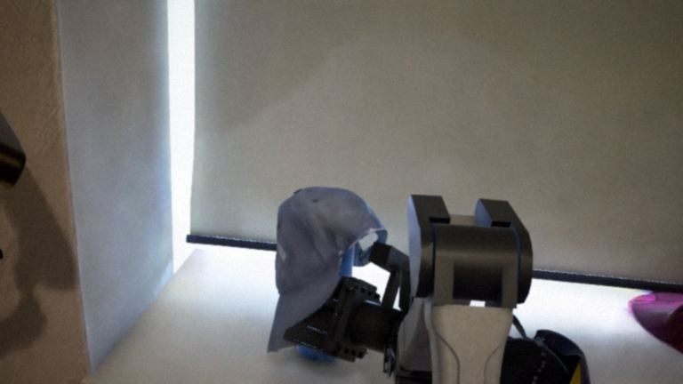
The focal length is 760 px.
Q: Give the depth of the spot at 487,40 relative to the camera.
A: ~114.6 centimetres
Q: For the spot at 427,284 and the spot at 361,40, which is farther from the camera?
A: the spot at 361,40
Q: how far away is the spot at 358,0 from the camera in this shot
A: ~115.0 centimetres
